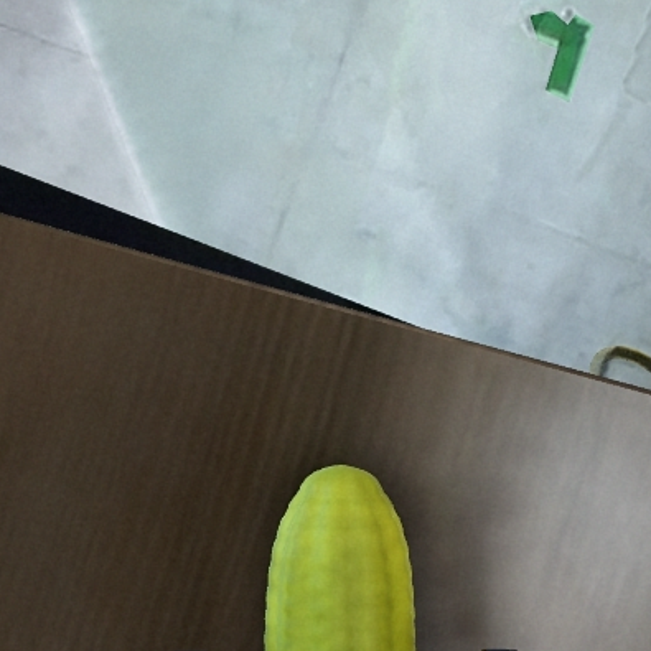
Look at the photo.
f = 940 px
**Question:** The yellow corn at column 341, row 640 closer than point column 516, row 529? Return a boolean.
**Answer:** true

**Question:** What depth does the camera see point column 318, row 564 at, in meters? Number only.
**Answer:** 0.187

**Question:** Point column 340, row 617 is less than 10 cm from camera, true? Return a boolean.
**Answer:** false

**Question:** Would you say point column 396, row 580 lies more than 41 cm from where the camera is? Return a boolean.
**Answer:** false

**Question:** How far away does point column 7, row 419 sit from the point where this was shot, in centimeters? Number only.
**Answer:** 21.8

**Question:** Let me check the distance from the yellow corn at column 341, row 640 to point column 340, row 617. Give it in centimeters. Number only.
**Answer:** 0.5

